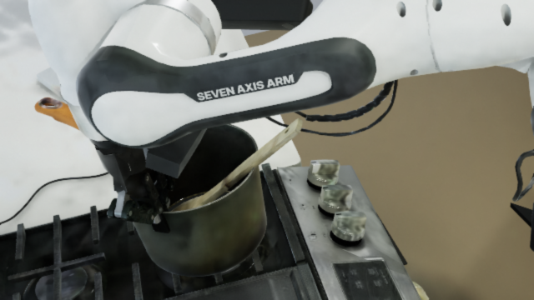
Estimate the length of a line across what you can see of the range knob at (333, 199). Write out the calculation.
Real size ~ 5.2 cm
Edge pixels: (318, 199), (351, 199)
Size in the image = 351 - 318 = 33 px
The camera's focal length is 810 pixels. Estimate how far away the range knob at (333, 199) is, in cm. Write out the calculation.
Depth = focal length * real size / size in the image = 810 * 5.2 / 33 = 127.6 cm
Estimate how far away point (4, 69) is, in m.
1.862
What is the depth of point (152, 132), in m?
0.703
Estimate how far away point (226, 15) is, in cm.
120.5
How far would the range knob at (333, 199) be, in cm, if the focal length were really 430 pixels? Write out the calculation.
Depth = focal length * real size / size in the image = 430 * 5.2 / 33 = 67.8 cm
